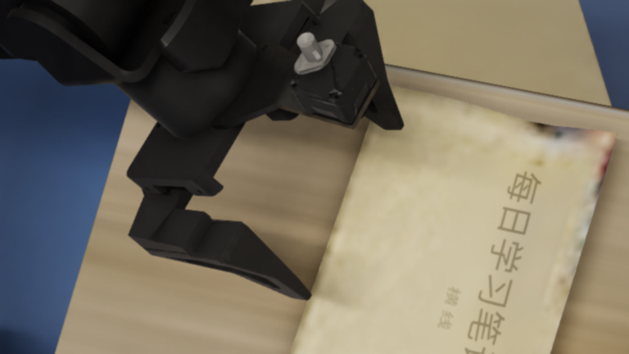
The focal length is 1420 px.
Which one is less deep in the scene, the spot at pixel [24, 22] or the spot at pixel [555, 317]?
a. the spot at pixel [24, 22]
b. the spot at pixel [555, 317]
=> a
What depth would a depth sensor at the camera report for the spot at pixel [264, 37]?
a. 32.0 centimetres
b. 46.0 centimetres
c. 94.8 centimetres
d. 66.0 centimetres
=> d
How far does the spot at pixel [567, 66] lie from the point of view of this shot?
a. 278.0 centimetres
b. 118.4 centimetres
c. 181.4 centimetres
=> b
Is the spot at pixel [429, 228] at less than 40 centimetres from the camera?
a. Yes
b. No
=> b
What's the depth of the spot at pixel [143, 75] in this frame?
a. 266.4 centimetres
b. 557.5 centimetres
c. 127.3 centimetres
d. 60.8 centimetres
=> d
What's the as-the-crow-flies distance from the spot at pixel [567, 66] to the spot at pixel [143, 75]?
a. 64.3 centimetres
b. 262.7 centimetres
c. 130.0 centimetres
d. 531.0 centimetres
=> a
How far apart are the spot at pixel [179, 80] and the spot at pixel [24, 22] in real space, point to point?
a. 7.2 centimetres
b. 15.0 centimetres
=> a
